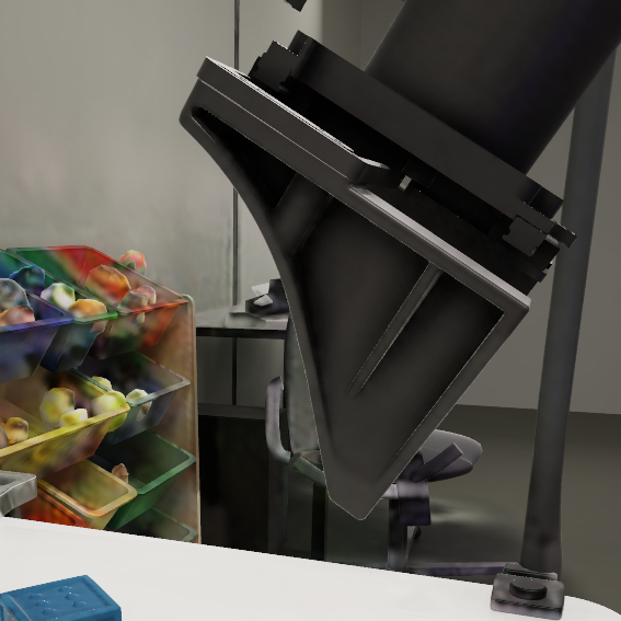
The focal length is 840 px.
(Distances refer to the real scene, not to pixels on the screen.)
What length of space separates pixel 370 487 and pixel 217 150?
0.10 metres

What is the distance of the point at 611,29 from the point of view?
23.9 cm

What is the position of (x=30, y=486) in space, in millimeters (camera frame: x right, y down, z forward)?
(-276, 173, 794)

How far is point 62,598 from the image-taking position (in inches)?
17.62

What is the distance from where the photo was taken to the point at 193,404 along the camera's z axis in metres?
2.02

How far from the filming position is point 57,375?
68.25 inches

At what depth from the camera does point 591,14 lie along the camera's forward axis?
23.3 centimetres

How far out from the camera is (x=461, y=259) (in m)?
0.21

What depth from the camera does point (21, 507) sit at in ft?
5.07

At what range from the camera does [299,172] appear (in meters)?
0.21

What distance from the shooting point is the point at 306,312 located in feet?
0.76

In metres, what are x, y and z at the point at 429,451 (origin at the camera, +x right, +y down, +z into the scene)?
(0.297, 0.361, 2.130)

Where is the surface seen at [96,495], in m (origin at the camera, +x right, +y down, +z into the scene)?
(-0.450, 0.390, 1.709)
